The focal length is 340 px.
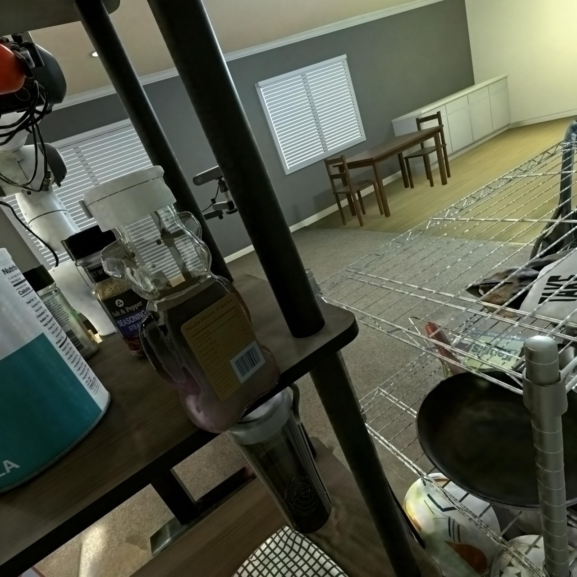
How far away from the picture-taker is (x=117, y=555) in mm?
1358

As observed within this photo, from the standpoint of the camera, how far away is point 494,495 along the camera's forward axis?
0.474 metres

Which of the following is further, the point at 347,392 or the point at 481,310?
the point at 481,310

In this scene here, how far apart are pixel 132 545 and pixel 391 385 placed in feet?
4.431

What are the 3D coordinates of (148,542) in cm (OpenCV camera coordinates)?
(-56.8, 102.9, 136.1)

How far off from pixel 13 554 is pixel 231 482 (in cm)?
139.9

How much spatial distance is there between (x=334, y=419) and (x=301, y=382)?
65.02 inches

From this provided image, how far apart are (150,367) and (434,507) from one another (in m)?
0.742

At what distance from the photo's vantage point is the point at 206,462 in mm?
1620

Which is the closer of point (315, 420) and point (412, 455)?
point (412, 455)

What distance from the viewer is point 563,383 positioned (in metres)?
0.266

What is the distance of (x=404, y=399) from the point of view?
5.019 feet

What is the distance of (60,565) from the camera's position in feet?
4.646

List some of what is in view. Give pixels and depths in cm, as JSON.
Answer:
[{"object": "tumbler", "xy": [308, 506], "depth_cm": 45.3}]

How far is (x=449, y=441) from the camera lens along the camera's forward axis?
0.571 metres

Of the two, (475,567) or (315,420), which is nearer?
(475,567)

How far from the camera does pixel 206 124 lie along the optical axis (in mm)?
206

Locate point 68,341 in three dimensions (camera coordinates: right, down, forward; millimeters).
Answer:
(-174, 42, 266)
